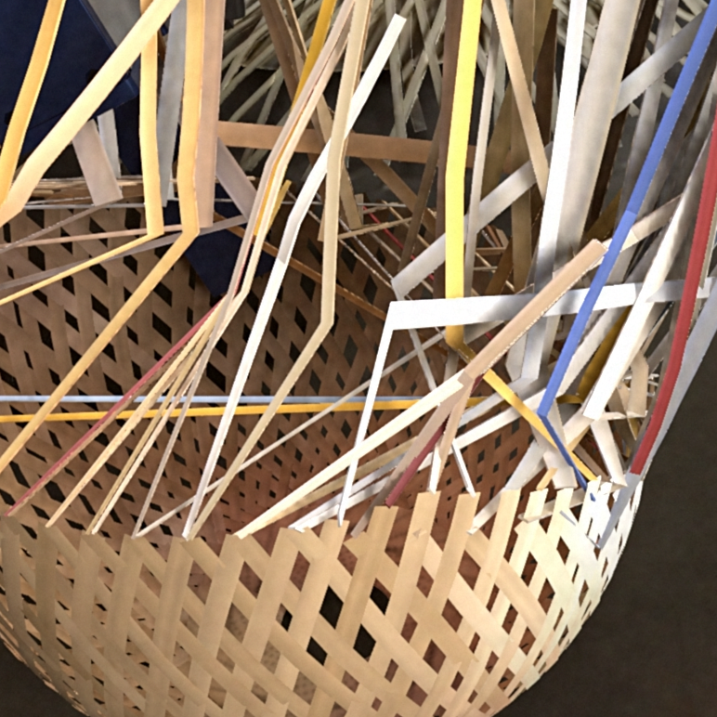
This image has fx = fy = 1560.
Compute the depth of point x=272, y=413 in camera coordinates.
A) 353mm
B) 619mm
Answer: A)
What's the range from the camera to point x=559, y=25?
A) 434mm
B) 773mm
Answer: B)
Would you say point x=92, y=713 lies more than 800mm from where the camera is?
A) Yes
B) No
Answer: B)
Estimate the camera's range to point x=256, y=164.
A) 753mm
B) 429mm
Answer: A)
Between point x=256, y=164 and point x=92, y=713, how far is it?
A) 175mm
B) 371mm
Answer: B)
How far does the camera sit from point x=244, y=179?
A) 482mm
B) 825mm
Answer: A)
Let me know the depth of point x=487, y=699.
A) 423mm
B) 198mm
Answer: A)
